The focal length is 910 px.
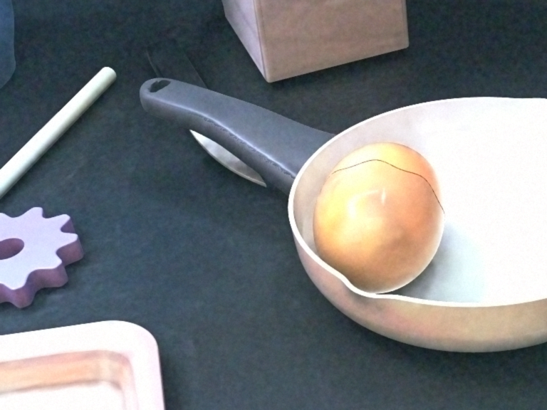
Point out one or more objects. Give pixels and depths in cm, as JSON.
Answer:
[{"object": "egg", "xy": [391, 215], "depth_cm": 27.3}, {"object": "white rod", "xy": [81, 104], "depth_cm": 43.8}]

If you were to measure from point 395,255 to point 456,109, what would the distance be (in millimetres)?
92

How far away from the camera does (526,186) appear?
0.33 meters

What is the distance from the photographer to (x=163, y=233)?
0.35 m

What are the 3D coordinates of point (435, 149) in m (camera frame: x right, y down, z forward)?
(0.062, -0.021, 0.348)

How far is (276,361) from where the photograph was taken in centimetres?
28.5

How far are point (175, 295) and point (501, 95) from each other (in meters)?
0.18

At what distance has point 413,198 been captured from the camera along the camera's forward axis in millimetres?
278

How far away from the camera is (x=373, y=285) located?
27.9 cm

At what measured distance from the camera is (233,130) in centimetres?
34.0

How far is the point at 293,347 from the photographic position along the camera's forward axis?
289 mm

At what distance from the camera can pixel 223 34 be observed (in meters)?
0.50

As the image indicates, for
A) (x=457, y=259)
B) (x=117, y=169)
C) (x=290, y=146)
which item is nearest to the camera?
(x=457, y=259)

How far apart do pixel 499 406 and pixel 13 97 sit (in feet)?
1.03

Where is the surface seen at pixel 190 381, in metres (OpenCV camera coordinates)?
(-0.026, 0.055, 0.283)

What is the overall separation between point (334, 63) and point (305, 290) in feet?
0.52

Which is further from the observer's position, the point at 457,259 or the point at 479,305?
the point at 457,259

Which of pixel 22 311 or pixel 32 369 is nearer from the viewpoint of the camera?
pixel 32 369
